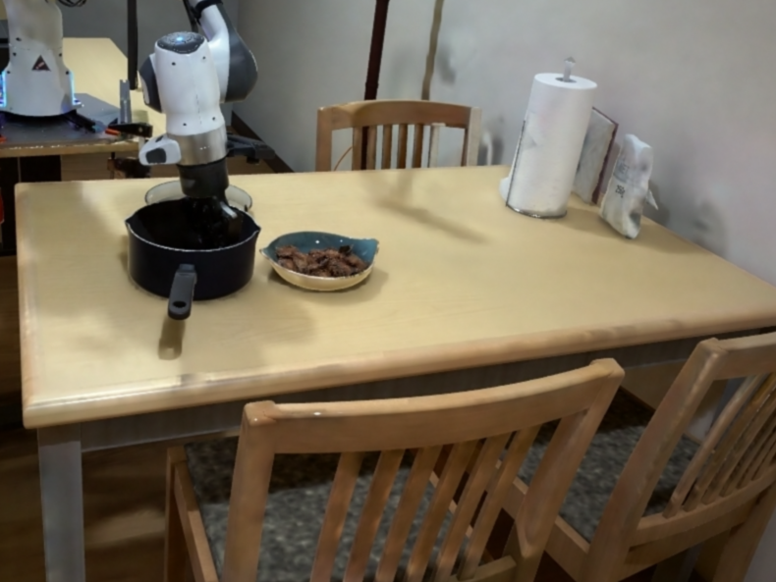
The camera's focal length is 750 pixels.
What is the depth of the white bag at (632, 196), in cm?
150.8
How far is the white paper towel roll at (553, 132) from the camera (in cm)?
156.7
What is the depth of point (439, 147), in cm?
247.9
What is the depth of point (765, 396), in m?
1.09
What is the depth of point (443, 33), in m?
2.41
